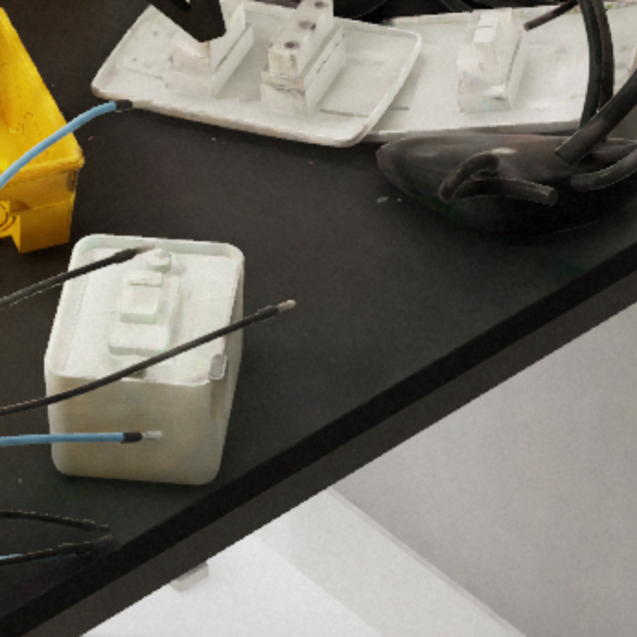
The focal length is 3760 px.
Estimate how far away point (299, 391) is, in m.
1.40
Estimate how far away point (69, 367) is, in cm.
134.1
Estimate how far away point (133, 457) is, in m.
1.35
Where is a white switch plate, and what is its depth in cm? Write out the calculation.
Pixel: (282, 57)
Edge pixels: (126, 33), (399, 87)
Size in the image = sqrt((399 - 126)**2 + (87 - 33)**2) = 278 px
Real size ~ 12.1 cm
Distance from the camera = focal length * real size / size in the image = 3760 * 12.1 / 278 = 163.7 cm
